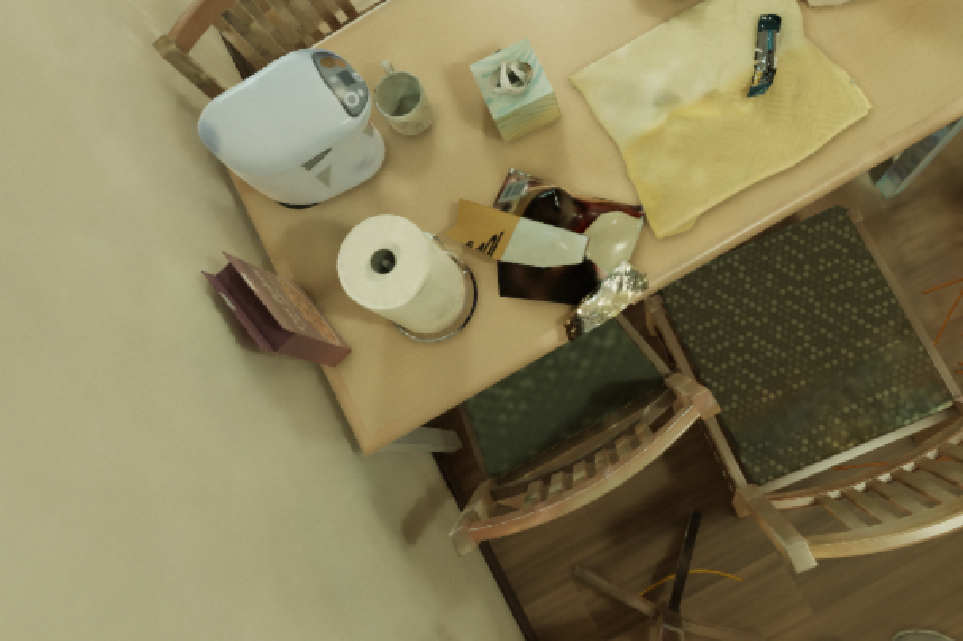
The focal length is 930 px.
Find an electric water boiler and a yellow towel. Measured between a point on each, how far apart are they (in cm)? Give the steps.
Electric water boiler: pixel (291, 161), depth ~ 154.6 cm
Yellow towel: pixel (698, 84), depth ~ 163.4 cm
Gap across the image ~ 71.7 cm
Depth gap = 163.4 - 154.6 = 8.8 cm
Straight-line distance = sqrt(gap across the image**2 + depth gap**2) = sqrt(71.7**2 + 8.8**2) = 72.2 cm
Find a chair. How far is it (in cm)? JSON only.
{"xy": [800, 383], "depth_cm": 180.1}
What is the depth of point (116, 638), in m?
0.79
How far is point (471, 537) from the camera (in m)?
1.46
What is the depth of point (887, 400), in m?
1.76
